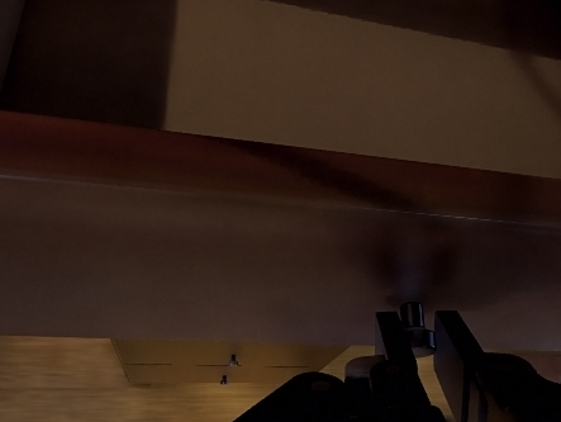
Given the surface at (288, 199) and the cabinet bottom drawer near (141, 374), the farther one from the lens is the cabinet bottom drawer near (141, 374).
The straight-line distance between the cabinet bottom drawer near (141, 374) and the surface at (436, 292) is 90 centimeters.
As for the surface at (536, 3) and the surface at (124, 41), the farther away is the surface at (536, 3).
